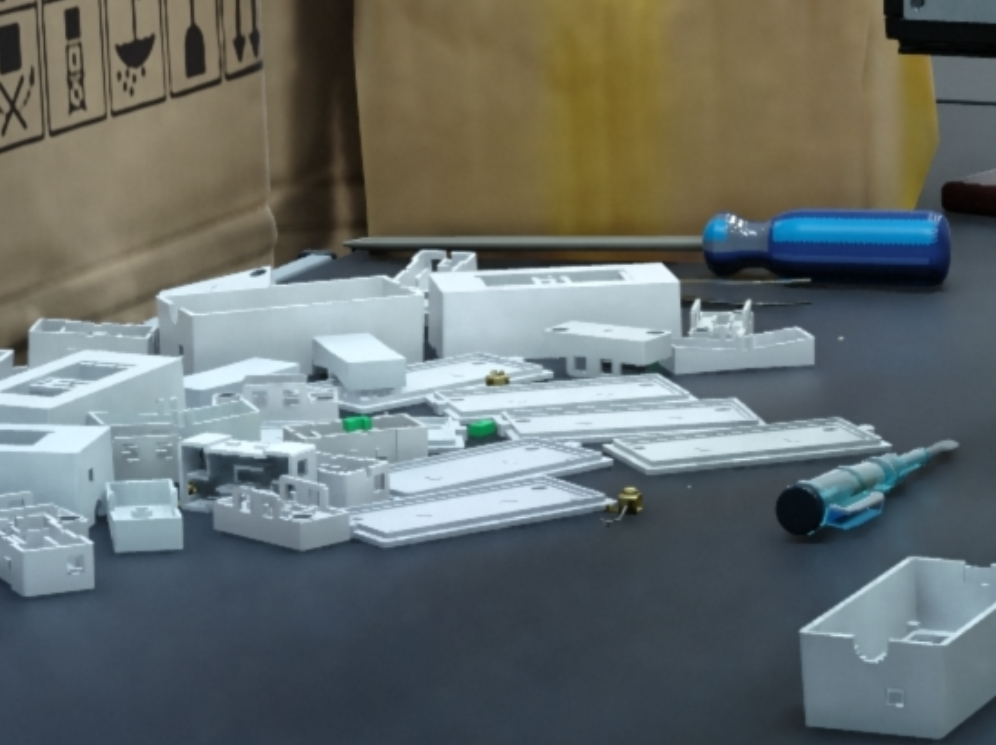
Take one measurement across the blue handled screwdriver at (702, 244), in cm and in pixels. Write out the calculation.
Physical size ≈ 21.7 cm
Opposite edges: (361, 238), (950, 249)
Size in the image = √((950 − 361)² + (249 − 238)²) = 589 px
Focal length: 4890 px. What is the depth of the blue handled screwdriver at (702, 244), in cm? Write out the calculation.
Distance = focal length × physical size / size in the image = 4890 × 21.7 / 589 = 180.2 cm
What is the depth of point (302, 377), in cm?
147.3
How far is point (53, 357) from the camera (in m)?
1.54
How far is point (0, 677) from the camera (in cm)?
118.8
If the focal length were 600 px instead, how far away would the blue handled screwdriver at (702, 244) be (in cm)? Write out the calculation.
Distance = focal length × physical size / size in the image = 600 × 21.7 / 589 = 22.1 cm
